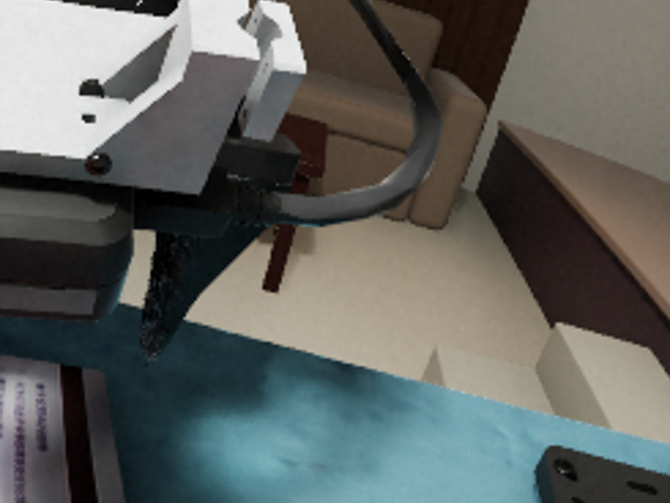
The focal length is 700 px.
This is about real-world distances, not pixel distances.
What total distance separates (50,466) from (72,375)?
5.0 cm

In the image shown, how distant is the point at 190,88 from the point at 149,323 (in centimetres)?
13.8

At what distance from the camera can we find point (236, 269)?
83.80 inches

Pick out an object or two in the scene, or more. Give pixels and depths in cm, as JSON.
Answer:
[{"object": "lilac card", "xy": [42, 452], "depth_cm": 19.3}]

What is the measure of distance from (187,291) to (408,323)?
194.6cm

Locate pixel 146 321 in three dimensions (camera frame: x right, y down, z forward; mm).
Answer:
(-63, 23, 227)

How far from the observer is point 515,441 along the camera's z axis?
28.4 cm

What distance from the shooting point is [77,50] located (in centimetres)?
12.0

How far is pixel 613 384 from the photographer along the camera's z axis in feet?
4.840

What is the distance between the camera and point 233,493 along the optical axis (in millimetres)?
212

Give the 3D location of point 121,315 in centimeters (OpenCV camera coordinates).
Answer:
(-9.1, 2.6, 28.8)

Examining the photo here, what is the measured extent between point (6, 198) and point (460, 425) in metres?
0.226

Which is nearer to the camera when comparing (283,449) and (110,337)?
(283,449)

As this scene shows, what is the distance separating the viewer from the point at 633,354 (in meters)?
1.667

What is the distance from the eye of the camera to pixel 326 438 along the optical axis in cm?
25.1

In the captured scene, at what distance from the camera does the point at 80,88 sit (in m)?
0.112
